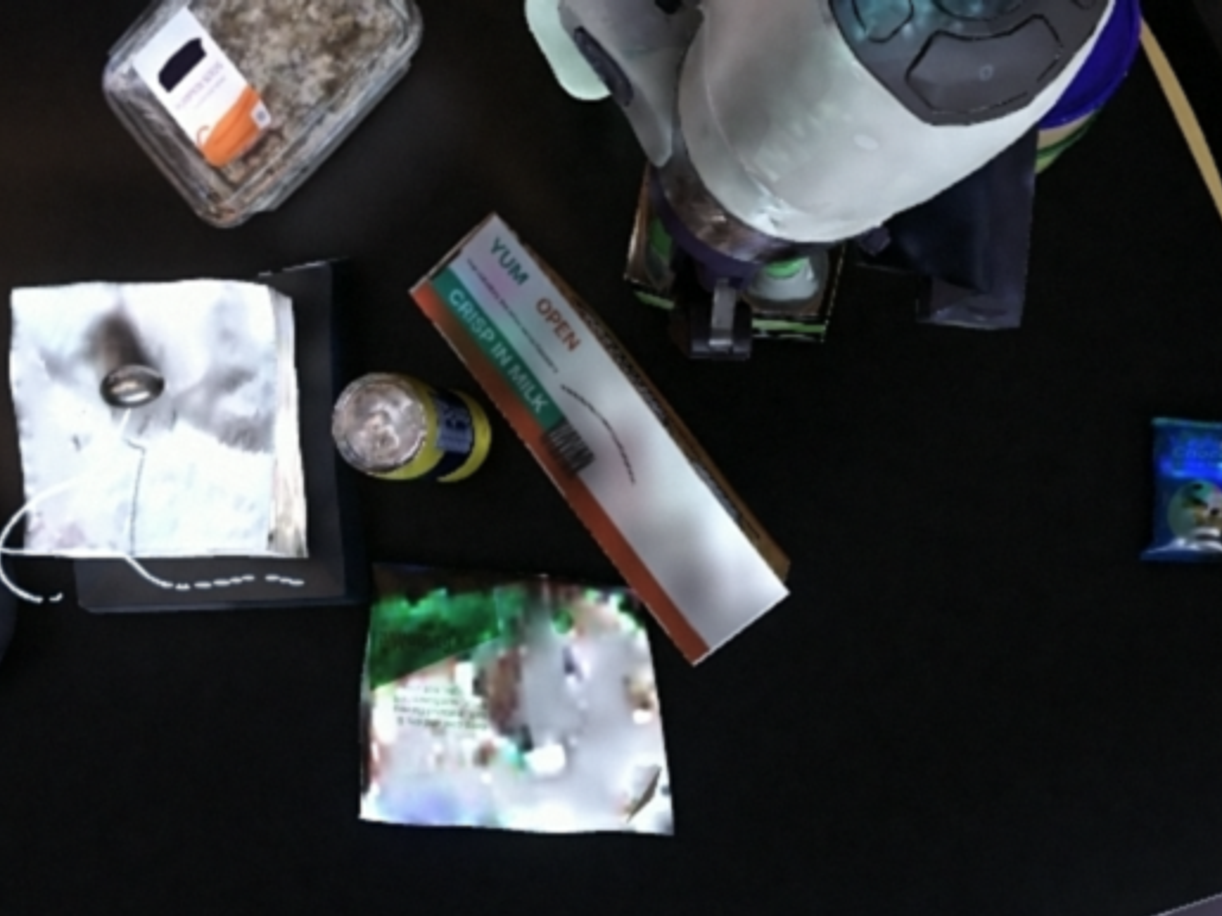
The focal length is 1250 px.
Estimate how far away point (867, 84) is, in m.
0.287
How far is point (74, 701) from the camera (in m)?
0.883
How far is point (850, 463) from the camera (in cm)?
76.0
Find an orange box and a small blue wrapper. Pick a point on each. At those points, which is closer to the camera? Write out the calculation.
Orange box: at (525, 314), depth ≈ 50.7 cm
Small blue wrapper: at (1192, 532), depth ≈ 70.9 cm
Depths: 50.7 < 70.9
Closer: orange box
